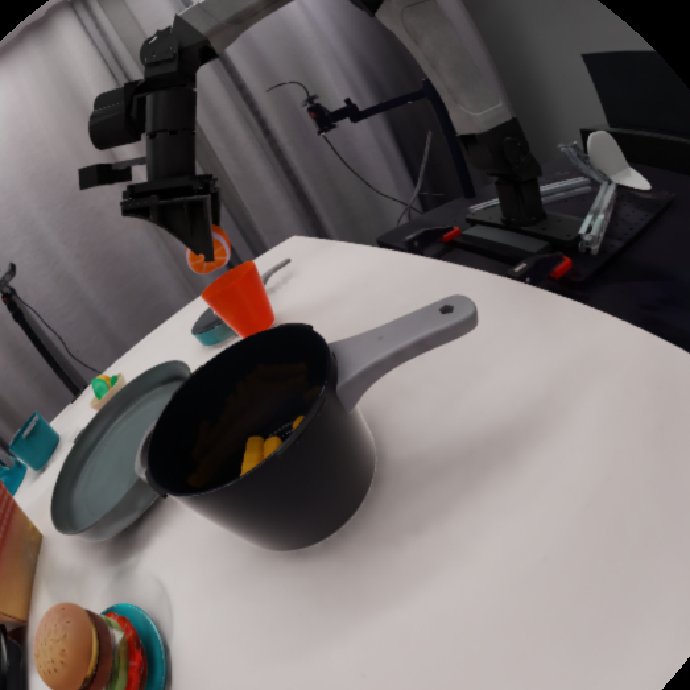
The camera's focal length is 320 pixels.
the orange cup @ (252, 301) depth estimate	361 millimetres
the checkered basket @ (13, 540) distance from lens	179 millimetres
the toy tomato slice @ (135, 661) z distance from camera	87 millimetres
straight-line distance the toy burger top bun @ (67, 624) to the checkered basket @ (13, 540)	286 millimetres
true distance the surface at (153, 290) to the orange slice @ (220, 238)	1025 millimetres
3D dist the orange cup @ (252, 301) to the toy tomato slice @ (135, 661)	360 millimetres
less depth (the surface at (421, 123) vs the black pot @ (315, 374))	the black pot @ (315, 374)
